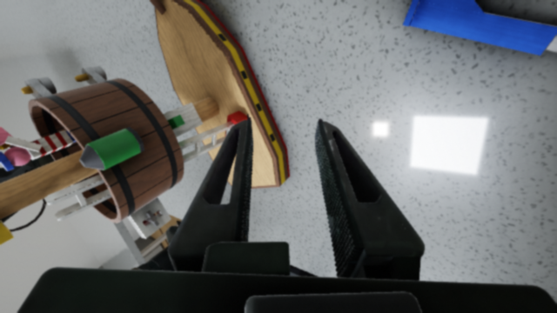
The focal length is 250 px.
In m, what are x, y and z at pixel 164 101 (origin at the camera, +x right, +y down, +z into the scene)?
(-0.174, -0.084, 0.380)

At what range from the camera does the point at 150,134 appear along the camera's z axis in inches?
7.06

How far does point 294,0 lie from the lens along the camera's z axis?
204mm

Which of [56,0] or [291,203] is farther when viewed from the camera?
[56,0]

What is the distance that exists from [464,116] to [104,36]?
48.1cm

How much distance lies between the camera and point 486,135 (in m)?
0.17

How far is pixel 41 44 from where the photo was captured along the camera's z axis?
0.54 meters

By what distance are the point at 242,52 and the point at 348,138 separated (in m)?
0.14

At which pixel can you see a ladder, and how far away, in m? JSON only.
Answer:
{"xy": [97, 181], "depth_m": 0.171}

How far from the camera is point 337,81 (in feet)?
0.71

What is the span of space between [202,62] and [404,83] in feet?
0.63

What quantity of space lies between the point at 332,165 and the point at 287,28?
0.561 feet

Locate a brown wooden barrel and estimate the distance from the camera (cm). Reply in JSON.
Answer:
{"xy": [130, 139], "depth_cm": 15.1}

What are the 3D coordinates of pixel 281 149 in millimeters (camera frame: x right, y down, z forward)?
(3, -8, 277)

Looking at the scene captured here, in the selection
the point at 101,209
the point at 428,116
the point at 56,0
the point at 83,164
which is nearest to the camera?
the point at 83,164

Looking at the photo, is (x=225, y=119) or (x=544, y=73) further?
(x=225, y=119)

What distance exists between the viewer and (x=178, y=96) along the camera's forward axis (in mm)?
309

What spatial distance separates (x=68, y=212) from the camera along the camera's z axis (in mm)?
169

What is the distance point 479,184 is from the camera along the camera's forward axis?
192mm
